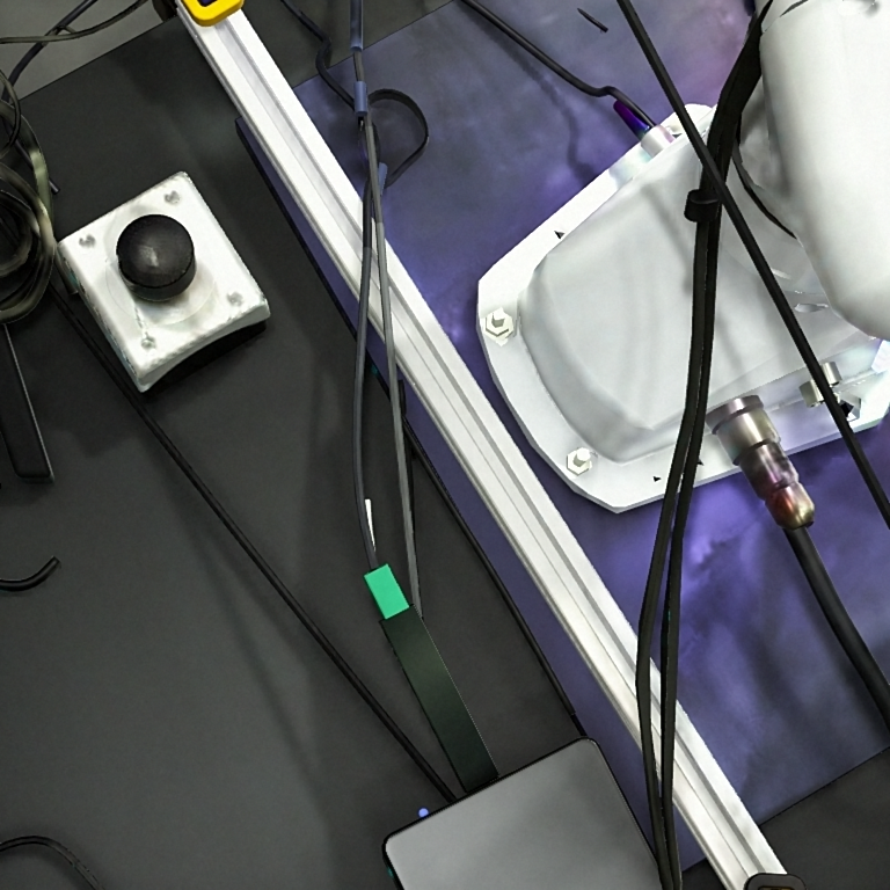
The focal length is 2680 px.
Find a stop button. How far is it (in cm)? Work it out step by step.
Location: (203, 304)
Opposite edges: (117, 207), (212, 361)
Size in pixels = √((212 - 117)² + (361 - 207)²) = 181 px
Real size ≈ 9.2 cm
Depth = focal length × real size / size in pixels = 2680 × 9.2 / 181 = 136.2 cm
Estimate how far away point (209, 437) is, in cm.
135.2
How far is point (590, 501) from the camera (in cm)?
132.8
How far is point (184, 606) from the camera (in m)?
1.333
